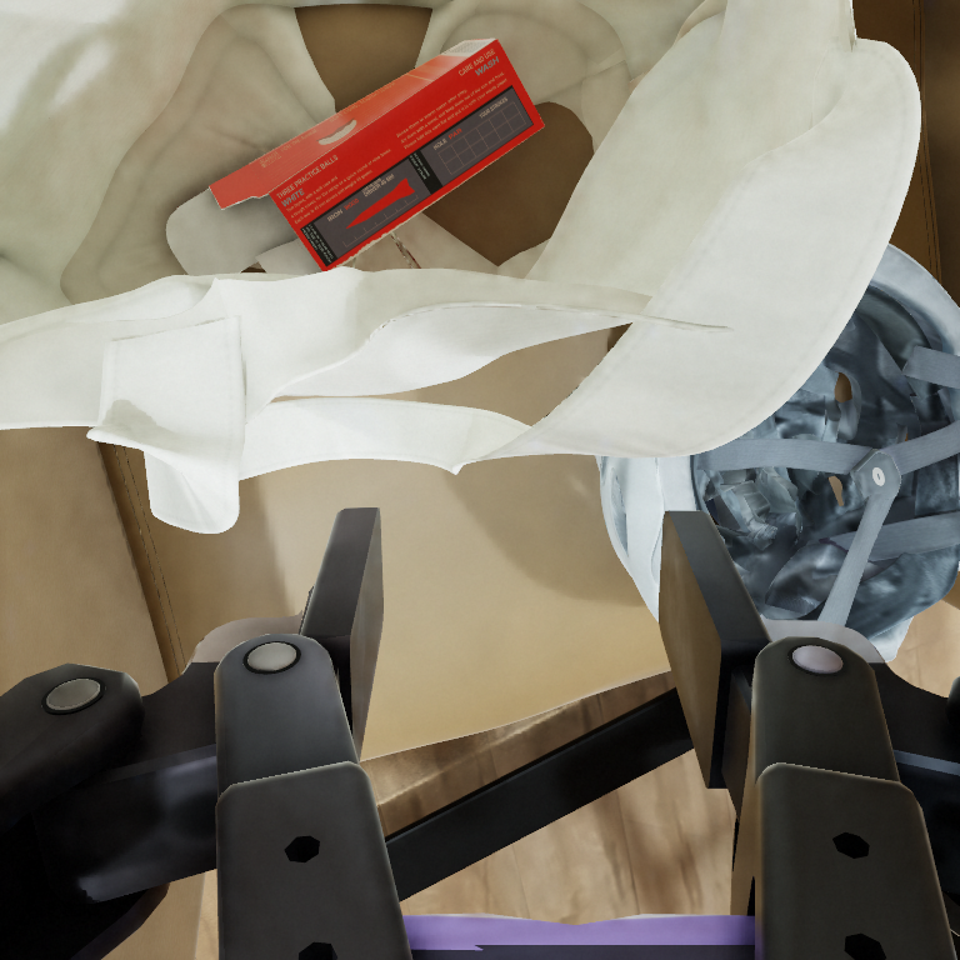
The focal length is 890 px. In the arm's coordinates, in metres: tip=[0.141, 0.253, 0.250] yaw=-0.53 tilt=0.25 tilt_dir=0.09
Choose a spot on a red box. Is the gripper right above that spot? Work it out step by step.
Red box: at (349, 156)
Spot straight below the gripper: (389, 377)
Offset right in the picture ~ -0.003 m
Offset up in the picture ~ 0.085 m
Picture right, in the arm's axes = (cos(yaw), sin(yaw)) = (cos(-0.53), sin(-0.53)) = (0.863, -0.506)
Picture up, in the arm's axes = (-sin(yaw), cos(yaw)) = (0.506, 0.863)
Move = offset right * picture right + offset up * picture up = -0.003 * (0.863, -0.506) + 0.085 * (0.506, 0.863) = (0.040, 0.075) m
Target = tip + move = (0.141, 0.253) + (0.040, 0.075) = (0.181, 0.328) m
Distance to move = sqrt(0.040**2 + 0.075**2) = 0.085 m
Lined up (within 0.02 m)? 0.085 >= 0.02, so no
